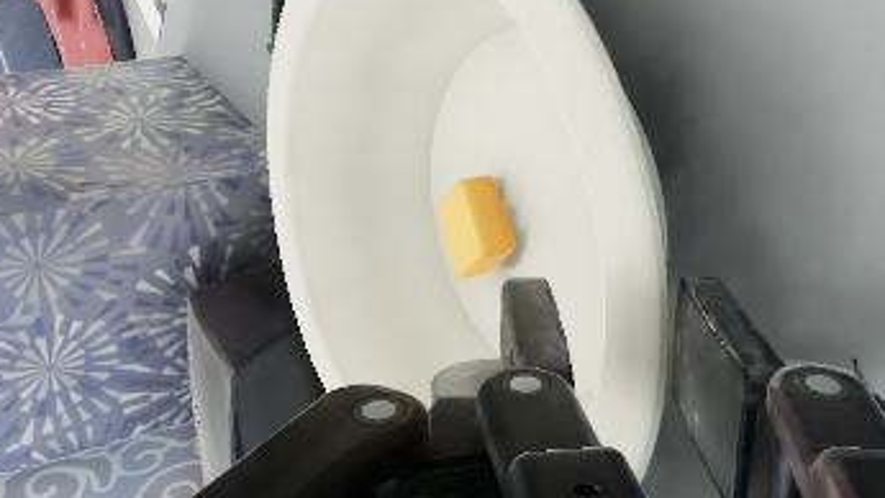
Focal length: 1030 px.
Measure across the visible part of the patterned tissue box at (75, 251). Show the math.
Real size ~ 14.9 cm
Edge pixels: (50, 69), (103, 446)
Size in pixels = sqrt((103 - 50)**2 + (446 - 69)**2) = 381 px
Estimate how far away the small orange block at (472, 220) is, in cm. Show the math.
Real size ~ 2.5 cm
Edge pixels: (459, 180), (489, 271)
Size in pixels = sqrt((489 - 459)**2 + (271 - 180)**2) = 96 px
Depth = focal length * real size / size in pixels = 1030 * 2.5 / 96 = 26.8 cm
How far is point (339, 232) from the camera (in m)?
0.29
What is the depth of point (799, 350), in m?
0.19
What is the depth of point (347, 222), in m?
0.29
